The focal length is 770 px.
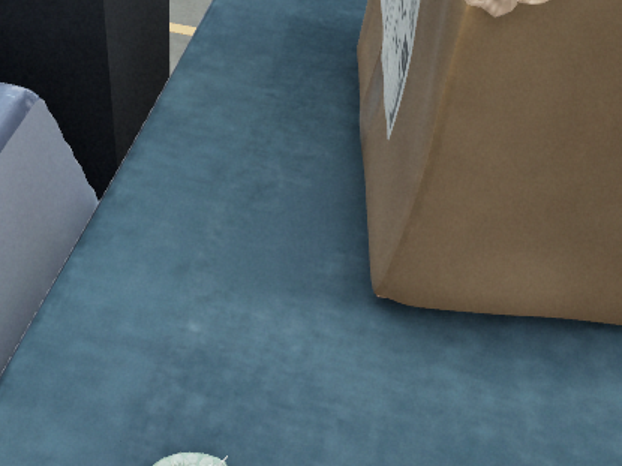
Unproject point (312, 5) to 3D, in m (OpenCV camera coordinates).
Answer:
(-0.003, -0.156, 0.581)

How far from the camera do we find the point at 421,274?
0.370m

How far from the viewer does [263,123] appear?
1.575 feet

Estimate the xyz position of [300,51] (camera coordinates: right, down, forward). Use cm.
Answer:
(-1.0, -11.6, 53.8)

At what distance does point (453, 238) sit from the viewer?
0.355 m

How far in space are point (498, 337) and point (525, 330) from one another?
15 mm

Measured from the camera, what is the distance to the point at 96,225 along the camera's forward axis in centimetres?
40.3

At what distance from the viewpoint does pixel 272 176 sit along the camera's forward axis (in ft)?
1.468

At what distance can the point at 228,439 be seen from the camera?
0.322 meters

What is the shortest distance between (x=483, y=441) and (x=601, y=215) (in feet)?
0.348

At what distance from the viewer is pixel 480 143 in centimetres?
31.8

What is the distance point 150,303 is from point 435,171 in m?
0.145

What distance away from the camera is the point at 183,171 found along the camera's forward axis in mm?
441

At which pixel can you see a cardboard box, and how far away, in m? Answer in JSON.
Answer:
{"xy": [510, 120], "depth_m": 0.312}
